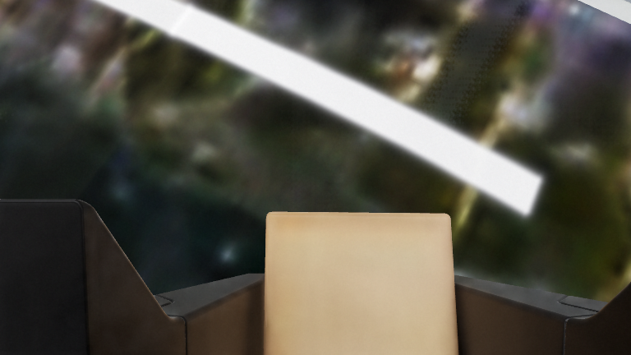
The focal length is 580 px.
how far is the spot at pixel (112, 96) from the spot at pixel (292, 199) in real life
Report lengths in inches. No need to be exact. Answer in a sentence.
The vector from the spot at pixel (292, 199) to the spot at pixel (112, 96) has a length of 2 inches.

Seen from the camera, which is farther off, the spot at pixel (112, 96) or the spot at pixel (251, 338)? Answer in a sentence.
Between the spot at pixel (112, 96) and the spot at pixel (251, 338), the one lying at greater depth is the spot at pixel (112, 96).

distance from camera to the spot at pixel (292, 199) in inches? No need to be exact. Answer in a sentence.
The estimated depth of the spot at pixel (292, 199) from the camera is 6 inches.

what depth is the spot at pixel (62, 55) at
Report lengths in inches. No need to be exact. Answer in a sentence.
The spot at pixel (62, 55) is at a depth of 7 inches.

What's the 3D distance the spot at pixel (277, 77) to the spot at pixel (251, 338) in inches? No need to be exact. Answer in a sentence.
The spot at pixel (251, 338) lies at a distance from the spot at pixel (277, 77) of about 4 inches.

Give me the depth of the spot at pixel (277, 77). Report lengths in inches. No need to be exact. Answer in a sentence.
From the viewpoint of this photo, the spot at pixel (277, 77) is 7 inches away.

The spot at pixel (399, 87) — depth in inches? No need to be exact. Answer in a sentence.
Relative to the camera, the spot at pixel (399, 87) sits at a depth of 7 inches.

